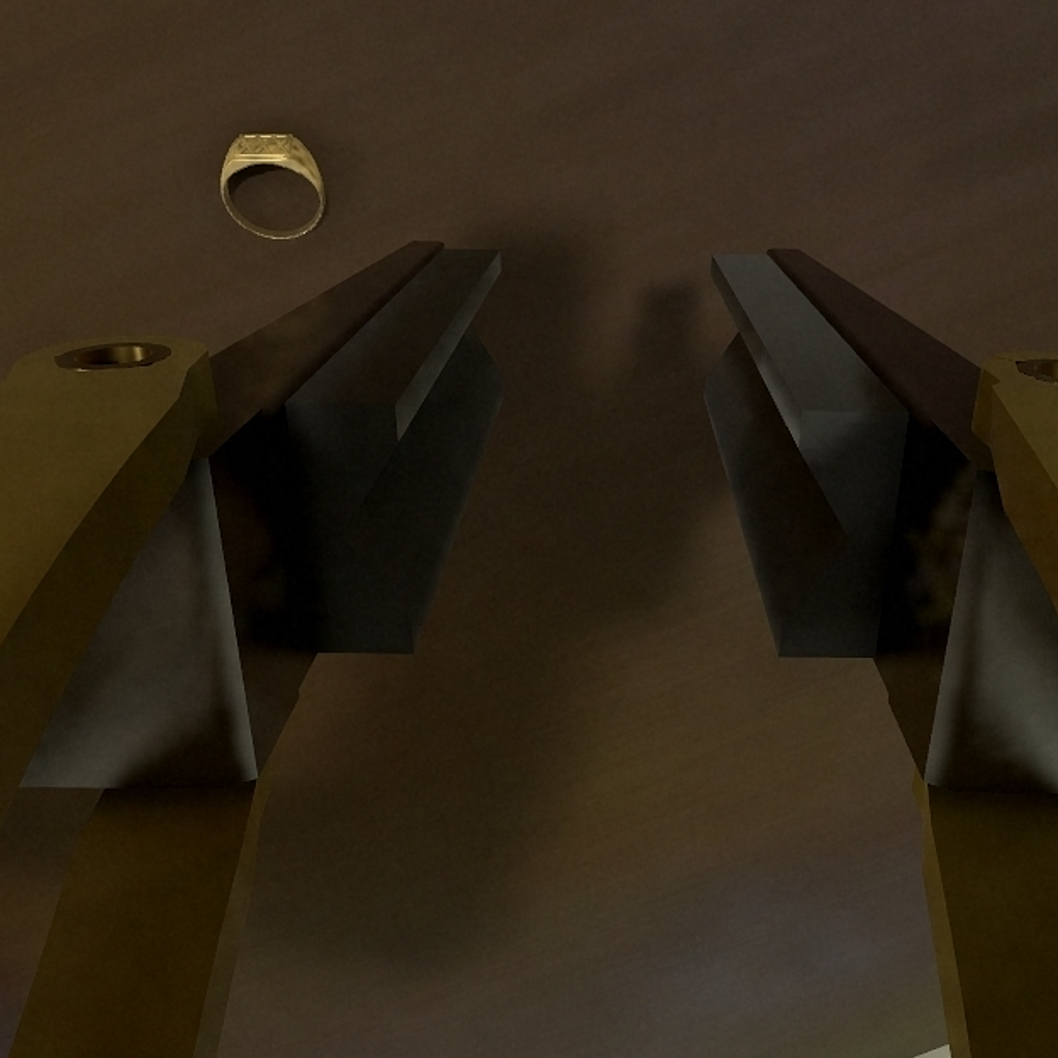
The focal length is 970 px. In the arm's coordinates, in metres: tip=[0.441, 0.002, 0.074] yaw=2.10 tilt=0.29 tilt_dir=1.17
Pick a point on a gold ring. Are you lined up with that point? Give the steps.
Gold ring: at (283, 144)
Going straight down, the gripper lands at: (539, 144)
Offset right in the picture ~ -0.050 m
Offset up in the picture ~ 0.002 m
Picture right, in the arm's axes = (cos(yaw), sin(yaw)) = (cos(2.10), sin(2.10)) = (-0.505, 0.863)
Picture up, in the arm's axes = (-sin(yaw), cos(yaw)) = (-0.863, -0.505)
Move = offset right * picture right + offset up * picture up = -0.050 * (-0.505, 0.863) + 0.002 * (-0.863, -0.505) = (0.024, -0.044) m
New position = tip + move = (0.441, 0.002) + (0.024, -0.044) = (0.465, -0.042) m
Length of the move = sqrt(0.024**2 + (-0.044)**2) = 0.050 m
Lined up (within 0.02 m)? 0.050 >= 0.02, so no
